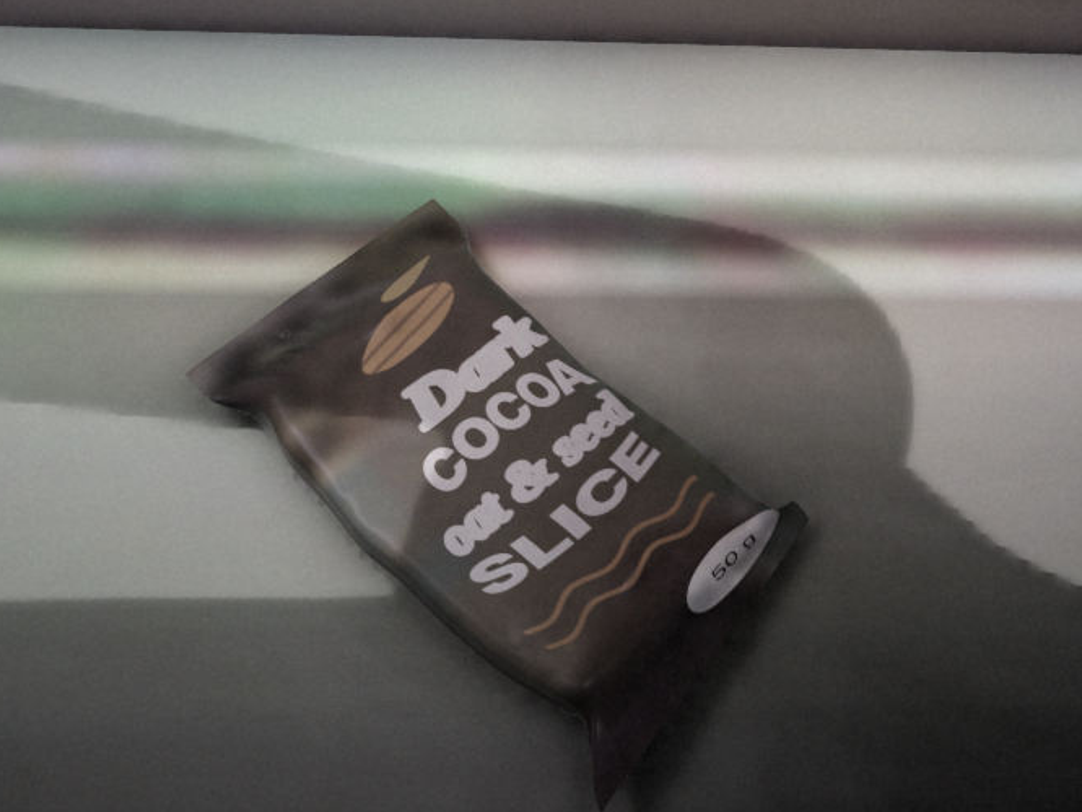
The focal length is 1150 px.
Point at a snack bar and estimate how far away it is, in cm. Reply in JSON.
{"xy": [646, 534], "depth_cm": 22.8}
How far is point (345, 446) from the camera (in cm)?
23.4
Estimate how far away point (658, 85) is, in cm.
31.1
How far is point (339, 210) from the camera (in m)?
0.282
